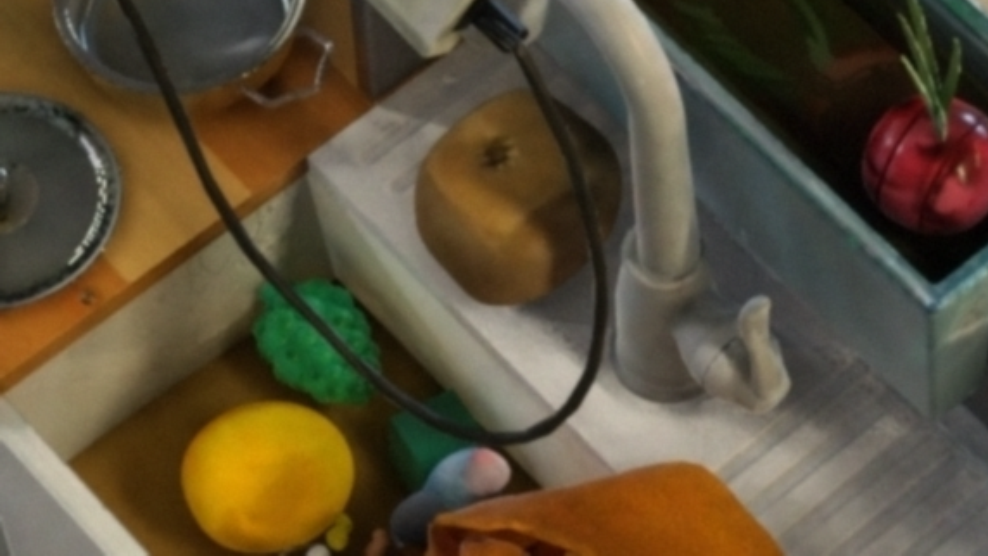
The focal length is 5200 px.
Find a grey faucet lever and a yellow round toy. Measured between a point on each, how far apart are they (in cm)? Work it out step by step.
Grey faucet lever: pixel (753, 360), depth ≈ 191.0 cm
Yellow round toy: pixel (247, 475), depth ≈ 200.4 cm
Gap across the image ≈ 20.4 cm
Depth gap = 200.4 − 191.0 = 9.4 cm
Straight-line distance = √(gap across the image² + depth gap²) = √(20.4² + 9.4²) = 22.5 cm
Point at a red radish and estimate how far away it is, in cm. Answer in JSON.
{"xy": [919, 149], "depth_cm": 184.5}
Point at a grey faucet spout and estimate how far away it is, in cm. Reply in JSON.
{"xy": [638, 61], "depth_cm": 182.6}
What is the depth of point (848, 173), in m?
1.890
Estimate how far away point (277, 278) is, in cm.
178.7
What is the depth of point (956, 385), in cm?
190.6
